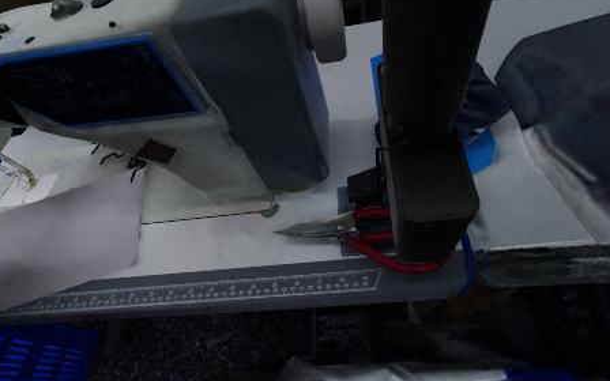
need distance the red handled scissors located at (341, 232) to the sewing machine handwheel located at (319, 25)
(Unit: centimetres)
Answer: 20
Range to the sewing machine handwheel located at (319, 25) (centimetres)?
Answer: 25
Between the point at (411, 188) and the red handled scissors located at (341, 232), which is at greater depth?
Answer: red handled scissors located at (341, 232)
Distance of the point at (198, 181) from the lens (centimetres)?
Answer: 38
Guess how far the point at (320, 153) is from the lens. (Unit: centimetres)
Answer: 34
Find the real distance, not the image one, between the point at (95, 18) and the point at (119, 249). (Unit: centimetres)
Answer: 28
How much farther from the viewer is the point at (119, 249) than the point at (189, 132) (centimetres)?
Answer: 10
